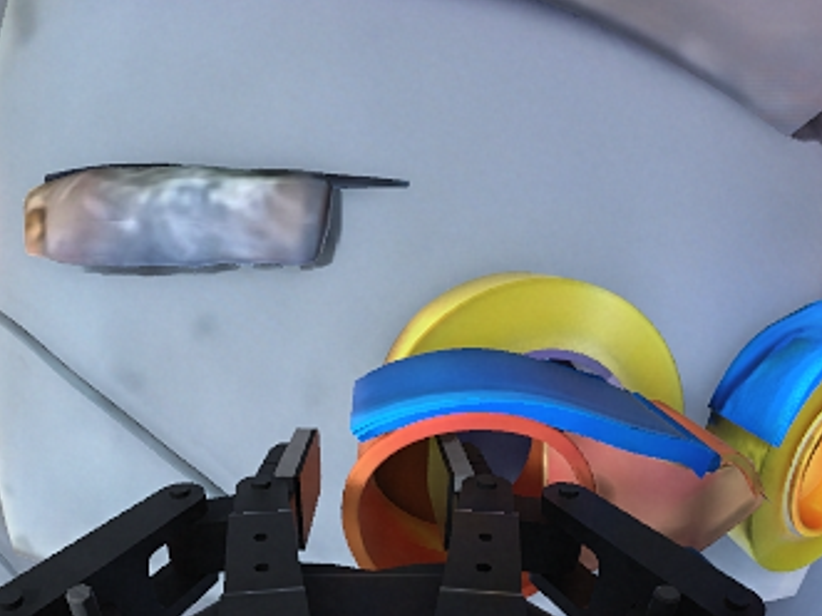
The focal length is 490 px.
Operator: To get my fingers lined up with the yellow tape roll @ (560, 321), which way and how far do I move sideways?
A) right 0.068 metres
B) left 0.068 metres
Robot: A
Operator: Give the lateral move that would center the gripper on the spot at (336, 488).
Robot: left 0.019 metres
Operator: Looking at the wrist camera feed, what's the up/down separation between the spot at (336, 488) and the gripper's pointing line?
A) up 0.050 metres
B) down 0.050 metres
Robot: B
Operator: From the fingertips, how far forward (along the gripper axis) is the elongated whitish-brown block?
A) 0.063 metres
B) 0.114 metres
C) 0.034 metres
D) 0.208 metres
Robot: A
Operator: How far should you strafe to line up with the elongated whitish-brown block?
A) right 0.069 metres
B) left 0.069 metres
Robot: B
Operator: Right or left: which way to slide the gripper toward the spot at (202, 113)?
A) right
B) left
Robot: B
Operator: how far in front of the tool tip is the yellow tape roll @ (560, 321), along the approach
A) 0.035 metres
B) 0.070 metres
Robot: A
